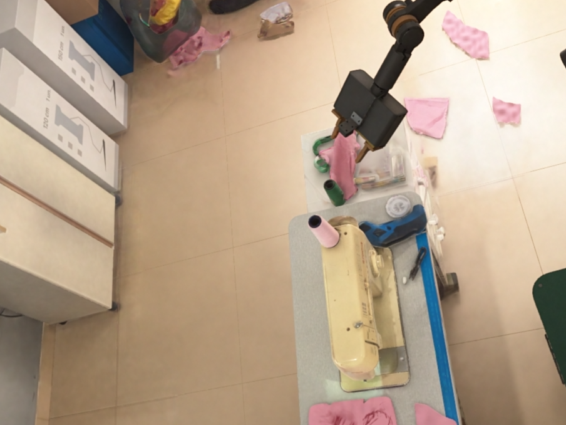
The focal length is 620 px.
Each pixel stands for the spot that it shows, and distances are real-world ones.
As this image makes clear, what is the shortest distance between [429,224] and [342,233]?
0.643m

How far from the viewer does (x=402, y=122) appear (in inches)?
75.12

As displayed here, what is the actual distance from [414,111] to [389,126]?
60.57 inches

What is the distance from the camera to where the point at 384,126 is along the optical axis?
1.239 meters

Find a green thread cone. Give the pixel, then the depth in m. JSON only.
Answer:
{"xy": [332, 192], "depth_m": 1.791}

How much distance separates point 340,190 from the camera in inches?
71.49

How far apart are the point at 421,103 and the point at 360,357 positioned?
1.593 meters

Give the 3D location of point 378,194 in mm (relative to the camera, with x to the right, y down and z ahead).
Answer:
(282, -53, 1838)

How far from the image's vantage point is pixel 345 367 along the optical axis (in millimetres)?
1418

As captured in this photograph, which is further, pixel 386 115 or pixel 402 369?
pixel 402 369

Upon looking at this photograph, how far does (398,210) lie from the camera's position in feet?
5.709

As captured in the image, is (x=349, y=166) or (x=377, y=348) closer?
(x=377, y=348)

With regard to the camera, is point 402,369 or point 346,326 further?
point 402,369

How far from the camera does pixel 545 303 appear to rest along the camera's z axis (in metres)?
1.980

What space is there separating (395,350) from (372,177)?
1.733 ft

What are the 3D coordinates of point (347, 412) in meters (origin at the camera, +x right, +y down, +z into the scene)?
(0.164, 0.505, 1.564)

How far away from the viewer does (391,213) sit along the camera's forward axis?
174.5cm

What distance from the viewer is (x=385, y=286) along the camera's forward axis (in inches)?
65.75

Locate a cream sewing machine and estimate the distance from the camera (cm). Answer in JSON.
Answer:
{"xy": [350, 274], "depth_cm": 149.0}

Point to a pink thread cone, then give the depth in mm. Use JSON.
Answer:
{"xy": [325, 237], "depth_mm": 1487}
